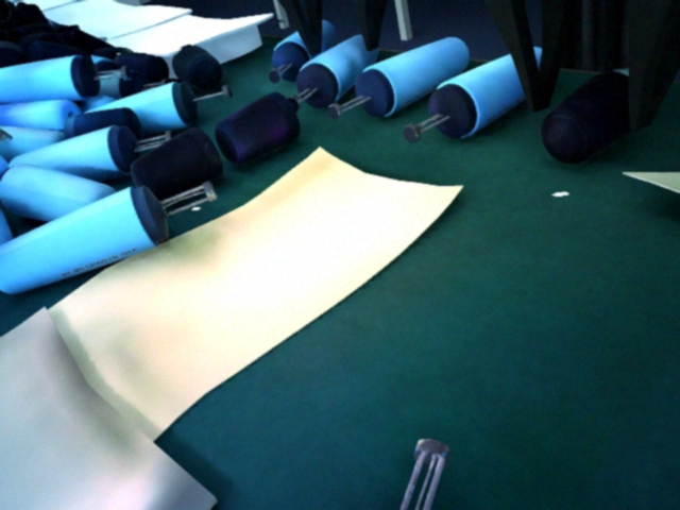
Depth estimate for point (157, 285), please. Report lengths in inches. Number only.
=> 12.9
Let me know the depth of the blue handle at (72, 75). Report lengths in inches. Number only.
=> 20.2
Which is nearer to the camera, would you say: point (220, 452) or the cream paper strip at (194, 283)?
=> point (220, 452)
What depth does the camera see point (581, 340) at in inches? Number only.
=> 9.3
